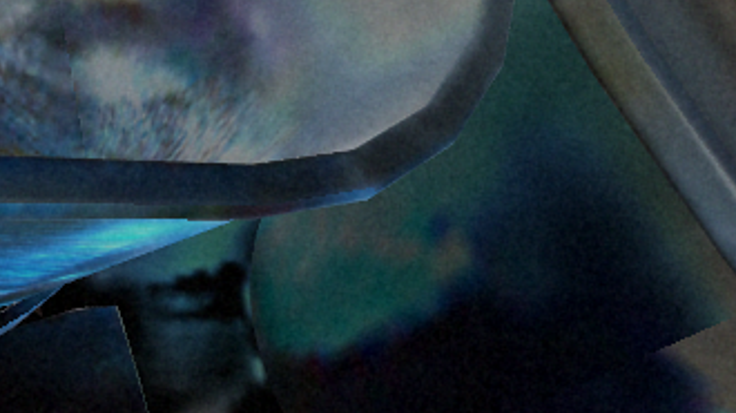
nearer item, the surface at x=618, y=235 vs the surface at x=422, y=170: The surface at x=618, y=235.
lens-to-surface at x=246, y=92 distance: 165 mm.
deeper of the surface at x=81, y=356 and the surface at x=340, y=193: The surface at x=81, y=356.
depth excess of the surface at x=311, y=335 over the surface at x=357, y=123: 87 mm.
distance between the surface at x=340, y=193 and the surface at x=357, y=123: 22 mm.
